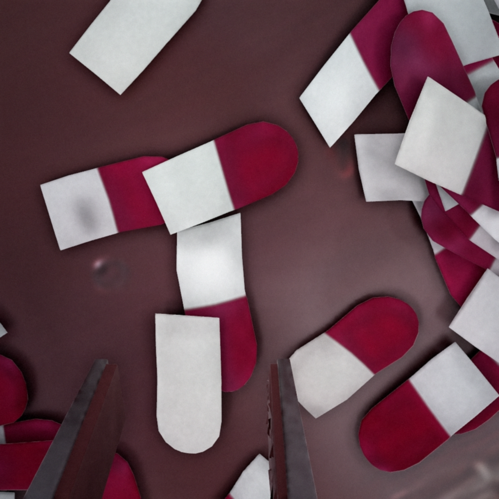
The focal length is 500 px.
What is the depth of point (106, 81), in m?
0.164
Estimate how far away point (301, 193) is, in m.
0.172
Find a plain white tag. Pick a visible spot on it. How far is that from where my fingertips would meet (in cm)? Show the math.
Where the fingertips would meet: pixel (193, 391), depth: about 14.5 cm
Plain white tag: pixel (182, 425), depth: about 17.5 cm
Ahead = object depth - fingertip depth = 17.5 - 14.5 = 3.0 cm
Right of the fingertips: about -0.7 cm
Down from the fingertips: about 2.1 cm
Distance = sqrt(ahead^2 + right^2 + down^2) = sqrt(3.0^2 + (-0.7)^2 + 2.1^2) = 3.7 cm
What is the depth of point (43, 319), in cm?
17.6
